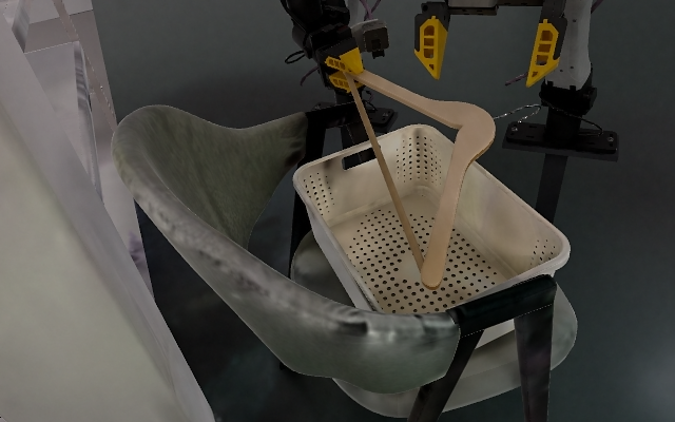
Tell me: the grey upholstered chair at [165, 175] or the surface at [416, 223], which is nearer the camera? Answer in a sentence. Of the grey upholstered chair at [165, 175] and the surface at [416, 223], the one in front from the camera's view is the grey upholstered chair at [165, 175].
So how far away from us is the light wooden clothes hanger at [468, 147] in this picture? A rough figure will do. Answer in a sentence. Relative to the camera, the light wooden clothes hanger at [468, 147] sits at a depth of 60 cm.
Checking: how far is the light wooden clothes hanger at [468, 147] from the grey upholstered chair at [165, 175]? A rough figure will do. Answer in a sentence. The estimated distance from the grey upholstered chair at [165, 175] to the light wooden clothes hanger at [468, 147] is 37 cm.
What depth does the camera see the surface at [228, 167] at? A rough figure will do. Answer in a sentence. The estimated depth of the surface at [228, 167] from the camera is 70 cm.
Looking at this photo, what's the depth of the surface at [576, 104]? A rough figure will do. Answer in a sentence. Measured from the camera, the surface at [576, 104] is 85 cm away.
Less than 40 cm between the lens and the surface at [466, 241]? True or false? False.
